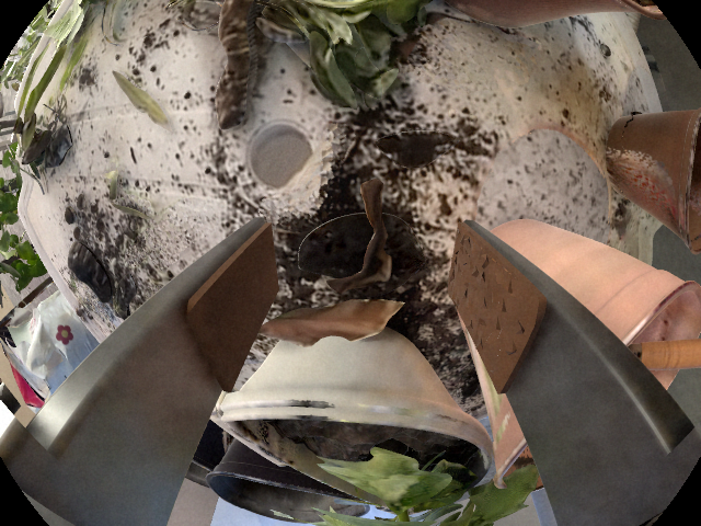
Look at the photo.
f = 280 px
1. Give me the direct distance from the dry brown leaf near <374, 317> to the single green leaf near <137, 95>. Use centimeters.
24.4 cm
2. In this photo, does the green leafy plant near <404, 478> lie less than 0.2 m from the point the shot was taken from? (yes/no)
Yes
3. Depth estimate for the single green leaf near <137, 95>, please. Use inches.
5.3 in
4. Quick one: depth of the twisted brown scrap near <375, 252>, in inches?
7.0 in
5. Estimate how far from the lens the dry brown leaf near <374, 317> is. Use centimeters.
18.6 cm
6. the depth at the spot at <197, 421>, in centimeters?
4.1 cm
